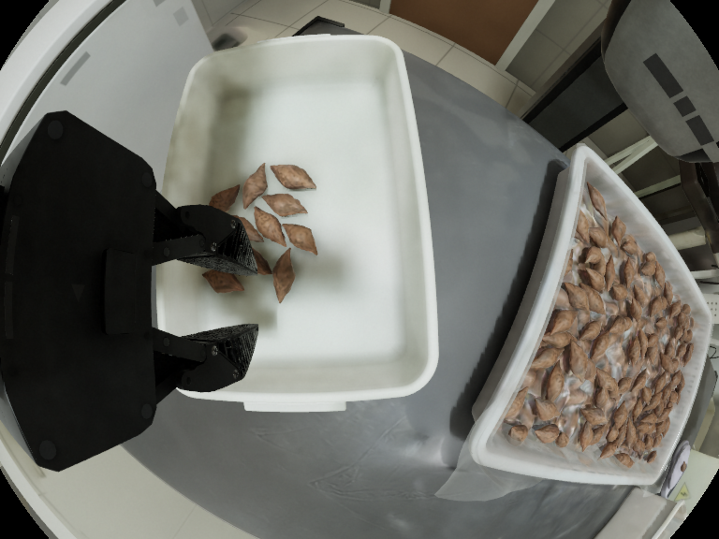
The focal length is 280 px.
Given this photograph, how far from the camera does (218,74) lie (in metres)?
0.268

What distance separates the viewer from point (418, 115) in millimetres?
323

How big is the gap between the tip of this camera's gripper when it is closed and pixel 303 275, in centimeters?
10.3

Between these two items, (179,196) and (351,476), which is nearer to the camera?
(179,196)

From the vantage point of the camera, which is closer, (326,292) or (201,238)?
(201,238)

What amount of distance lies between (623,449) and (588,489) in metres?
0.101

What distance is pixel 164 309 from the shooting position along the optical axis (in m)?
0.215

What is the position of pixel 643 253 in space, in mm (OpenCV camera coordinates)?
(483, -28, 307)

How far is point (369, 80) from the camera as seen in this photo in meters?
0.315

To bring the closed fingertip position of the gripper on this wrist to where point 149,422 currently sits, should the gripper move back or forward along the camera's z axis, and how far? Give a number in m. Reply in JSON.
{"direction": "back", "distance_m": 0.137}

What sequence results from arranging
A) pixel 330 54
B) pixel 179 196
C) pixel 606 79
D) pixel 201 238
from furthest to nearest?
pixel 606 79 > pixel 330 54 > pixel 179 196 > pixel 201 238

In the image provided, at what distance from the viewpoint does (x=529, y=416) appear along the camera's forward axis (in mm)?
269

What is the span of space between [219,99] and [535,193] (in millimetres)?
447

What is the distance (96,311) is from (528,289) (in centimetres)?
36.5

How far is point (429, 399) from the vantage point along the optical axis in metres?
0.293

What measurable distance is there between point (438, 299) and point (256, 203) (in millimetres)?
230

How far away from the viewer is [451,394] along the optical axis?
11.62 inches

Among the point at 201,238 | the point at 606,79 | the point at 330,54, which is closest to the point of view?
the point at 201,238

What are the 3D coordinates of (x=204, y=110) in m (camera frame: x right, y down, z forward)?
(-0.190, -0.194, 0.273)

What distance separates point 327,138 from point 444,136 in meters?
0.147

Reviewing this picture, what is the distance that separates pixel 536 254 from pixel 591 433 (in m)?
0.275

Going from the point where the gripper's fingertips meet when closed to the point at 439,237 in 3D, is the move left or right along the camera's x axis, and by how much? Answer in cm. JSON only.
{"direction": "right", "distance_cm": 16.8}

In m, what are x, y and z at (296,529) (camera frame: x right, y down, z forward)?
(-0.087, 0.356, 0.265)

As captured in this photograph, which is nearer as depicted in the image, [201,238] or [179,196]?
[201,238]

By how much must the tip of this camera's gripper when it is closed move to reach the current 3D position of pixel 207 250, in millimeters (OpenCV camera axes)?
(6, -31, -75)

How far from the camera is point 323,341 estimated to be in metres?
0.290

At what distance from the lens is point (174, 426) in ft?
0.886
